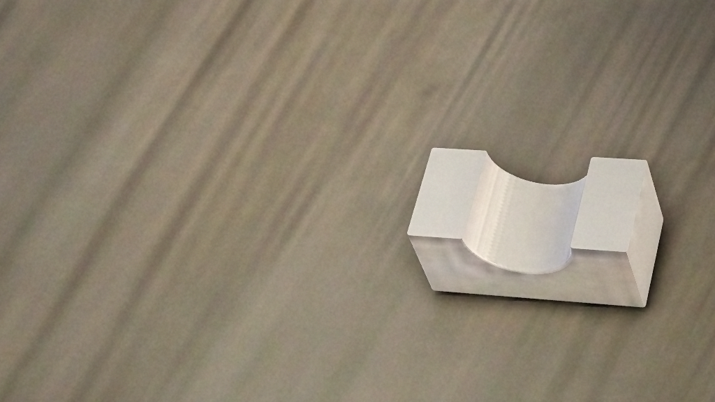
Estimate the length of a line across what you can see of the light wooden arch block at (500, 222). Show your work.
Physical size ≈ 6.8 cm
Opposite edges: (412, 215), (660, 235)
Apparent size = √((660 - 412)² + (235 - 215)²) = 249 px
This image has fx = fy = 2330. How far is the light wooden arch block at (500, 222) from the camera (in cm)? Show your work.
Depth = focal length · physical size / apparent size = 2330 · 6.8 / 249 = 63.6 cm
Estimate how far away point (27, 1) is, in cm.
76.8
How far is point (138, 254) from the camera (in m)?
0.69
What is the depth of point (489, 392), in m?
0.63
